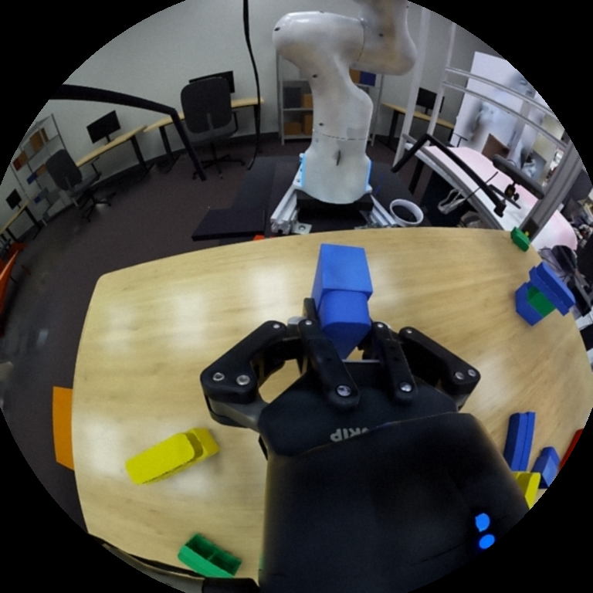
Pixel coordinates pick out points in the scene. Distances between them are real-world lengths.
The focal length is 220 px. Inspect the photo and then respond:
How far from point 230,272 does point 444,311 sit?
337 millimetres

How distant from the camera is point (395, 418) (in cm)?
6.4

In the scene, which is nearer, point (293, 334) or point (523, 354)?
point (293, 334)

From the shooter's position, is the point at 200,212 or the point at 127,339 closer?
the point at 127,339

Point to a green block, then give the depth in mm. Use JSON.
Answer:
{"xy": [539, 303], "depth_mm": 226}

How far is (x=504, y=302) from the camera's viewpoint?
29.2 centimetres

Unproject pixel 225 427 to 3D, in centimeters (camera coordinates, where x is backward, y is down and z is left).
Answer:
(-20.5, 14.7, 7.9)

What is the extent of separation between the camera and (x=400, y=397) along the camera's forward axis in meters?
0.068

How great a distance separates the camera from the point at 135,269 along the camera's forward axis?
33.0 centimetres

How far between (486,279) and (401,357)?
1.349 feet

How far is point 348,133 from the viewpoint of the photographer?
11.83 inches

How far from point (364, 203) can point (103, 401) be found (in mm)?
598

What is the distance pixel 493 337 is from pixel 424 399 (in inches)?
13.17

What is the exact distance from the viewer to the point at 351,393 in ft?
0.226

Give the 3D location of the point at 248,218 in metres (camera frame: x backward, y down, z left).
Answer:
(-0.492, -0.186, 0.116)

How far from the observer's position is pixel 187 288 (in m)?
0.306

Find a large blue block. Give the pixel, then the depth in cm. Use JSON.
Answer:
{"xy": [341, 282], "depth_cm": 12.6}

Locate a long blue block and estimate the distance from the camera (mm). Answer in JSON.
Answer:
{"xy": [537, 276], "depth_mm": 210}

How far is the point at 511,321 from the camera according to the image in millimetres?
269

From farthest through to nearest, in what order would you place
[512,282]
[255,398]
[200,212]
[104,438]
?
[200,212] → [512,282] → [104,438] → [255,398]

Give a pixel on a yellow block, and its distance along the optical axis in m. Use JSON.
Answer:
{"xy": [190, 444], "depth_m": 0.146}
